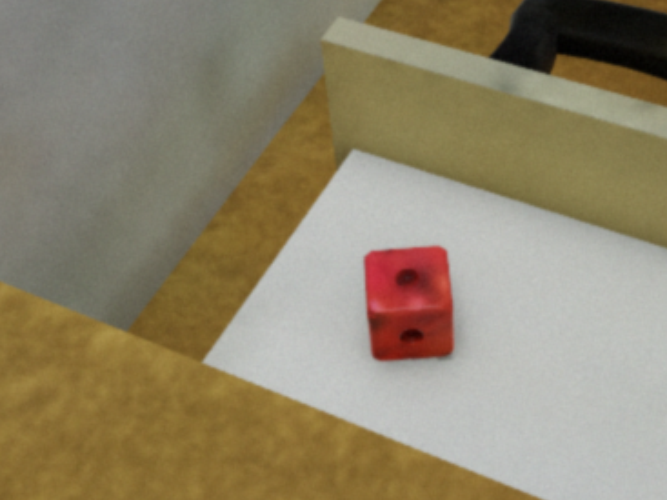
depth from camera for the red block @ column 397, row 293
19.8 inches.
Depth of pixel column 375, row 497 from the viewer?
13.8 inches.
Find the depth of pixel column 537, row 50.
22.1 inches.
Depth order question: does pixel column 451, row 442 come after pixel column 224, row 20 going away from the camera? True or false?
False.
